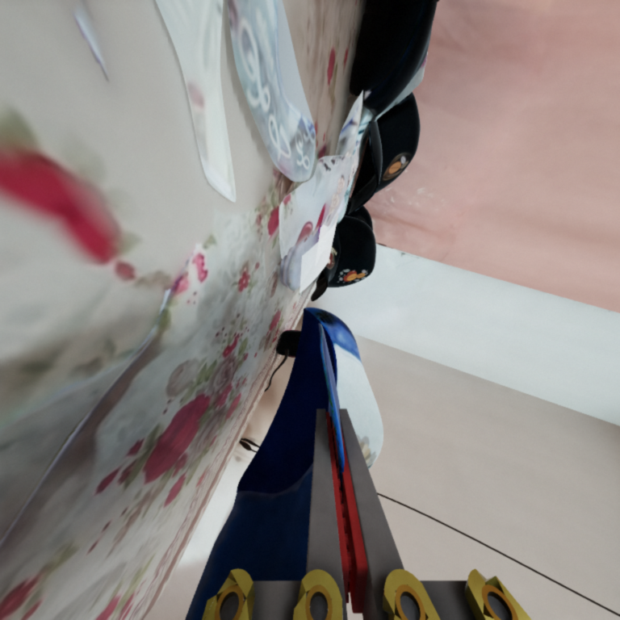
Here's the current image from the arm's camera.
1. Relative to the camera, is the spot at (492,603) nearer than the translucent strip at (195,38)? Reply YES or NO.
YES
2. Which is the more distant of the plain black cap at (388,66) and the clear plastic sheet at (278,87)? Answer in a sentence.
Given the plain black cap at (388,66) and the clear plastic sheet at (278,87), the farther one from the lens is the plain black cap.
3. Could you estimate how much farther the spot at (414,131) is from the camera than the white package at (316,256)? Round it. Answer in a sentence.
Behind the white package at (316,256), at a greater camera distance, sits the spot at (414,131), by 10 centimeters.
4. Find the distance between the spot at (230,518) and the camera. Round it. Answer in a sentence.
The range from the camera to the spot at (230,518) is 16 centimeters.
5. Which is more close to camera, the spot at (290,548) or the spot at (299,500)? Answer in a sentence.
Between the spot at (290,548) and the spot at (299,500), the one that comes first in depth is the spot at (290,548).
